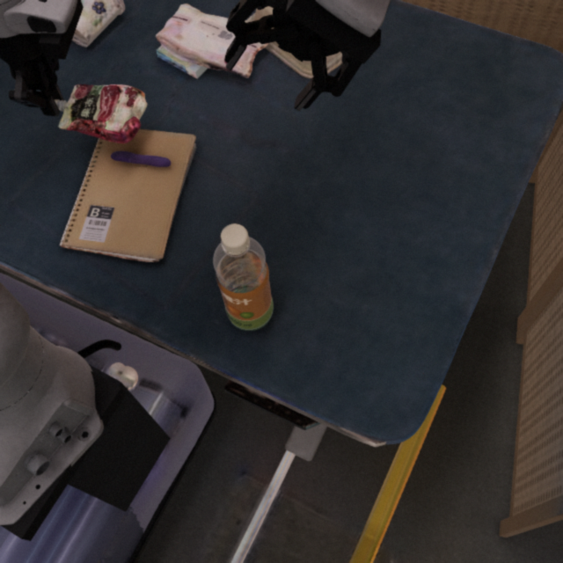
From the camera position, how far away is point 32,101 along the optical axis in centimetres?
87.3

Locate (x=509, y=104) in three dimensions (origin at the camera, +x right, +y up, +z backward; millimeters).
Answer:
(358, 278, -1033)

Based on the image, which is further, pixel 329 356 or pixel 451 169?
pixel 451 169

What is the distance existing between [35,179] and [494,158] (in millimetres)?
698

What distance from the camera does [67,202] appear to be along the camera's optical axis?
98.7 cm

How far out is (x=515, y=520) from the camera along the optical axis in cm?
134.6

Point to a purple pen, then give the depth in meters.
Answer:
(165, 163), 0.974 meters

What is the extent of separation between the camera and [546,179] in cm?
165.3

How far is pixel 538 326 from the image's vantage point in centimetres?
147.3

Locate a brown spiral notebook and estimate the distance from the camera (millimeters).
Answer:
[106,206], 964 millimeters

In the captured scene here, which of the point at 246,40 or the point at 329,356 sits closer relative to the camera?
the point at 246,40

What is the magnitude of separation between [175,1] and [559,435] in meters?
1.036

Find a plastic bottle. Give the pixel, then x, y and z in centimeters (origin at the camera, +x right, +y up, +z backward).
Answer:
[246,269], at (-3.9, 1.3, -73.1)

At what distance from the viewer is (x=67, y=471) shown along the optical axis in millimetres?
793

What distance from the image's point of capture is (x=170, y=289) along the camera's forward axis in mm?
917

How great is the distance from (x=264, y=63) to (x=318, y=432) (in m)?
0.851

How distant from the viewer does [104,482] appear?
962 millimetres

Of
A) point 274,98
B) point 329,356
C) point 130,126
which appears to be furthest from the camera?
point 274,98

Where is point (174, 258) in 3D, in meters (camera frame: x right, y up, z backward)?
(-0.152, 0.033, -0.938)

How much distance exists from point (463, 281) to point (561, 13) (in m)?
0.787
